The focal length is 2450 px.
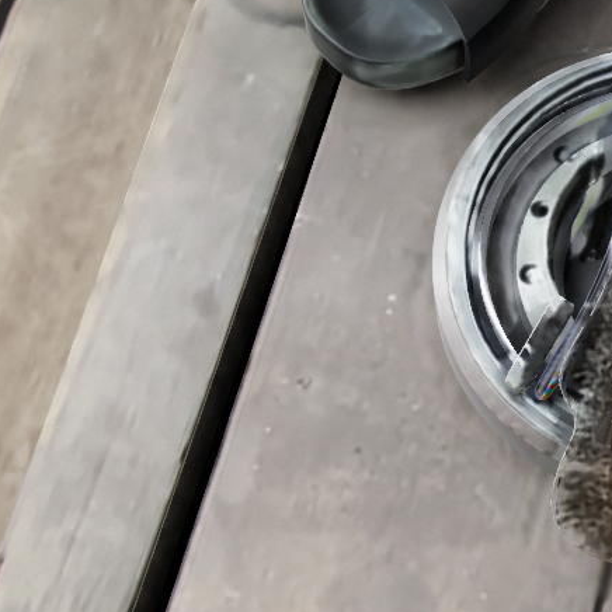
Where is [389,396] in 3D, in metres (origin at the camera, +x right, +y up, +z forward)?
(0.034, -0.037, 1.009)

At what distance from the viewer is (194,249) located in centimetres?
104.1

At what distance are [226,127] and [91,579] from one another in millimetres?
204

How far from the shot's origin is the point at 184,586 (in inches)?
39.02

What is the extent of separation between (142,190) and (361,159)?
0.10 meters

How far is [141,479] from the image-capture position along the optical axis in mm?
1008

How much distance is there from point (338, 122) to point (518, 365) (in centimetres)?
15.6

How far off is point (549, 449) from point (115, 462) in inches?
7.15

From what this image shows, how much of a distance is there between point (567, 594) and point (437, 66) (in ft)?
0.76

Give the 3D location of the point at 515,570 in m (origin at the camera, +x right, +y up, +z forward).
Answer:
(0.084, -0.106, 0.979)

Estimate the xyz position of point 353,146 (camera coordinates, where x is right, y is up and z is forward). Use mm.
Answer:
(20, 68, 1049)

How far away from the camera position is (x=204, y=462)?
1.04 metres

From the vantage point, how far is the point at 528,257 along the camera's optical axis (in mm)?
992

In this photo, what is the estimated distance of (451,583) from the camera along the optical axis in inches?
38.57

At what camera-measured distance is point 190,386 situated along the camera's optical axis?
102.0 cm

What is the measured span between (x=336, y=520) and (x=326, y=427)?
0.130 feet

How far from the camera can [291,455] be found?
100.5 cm

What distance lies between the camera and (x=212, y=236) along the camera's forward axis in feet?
3.42
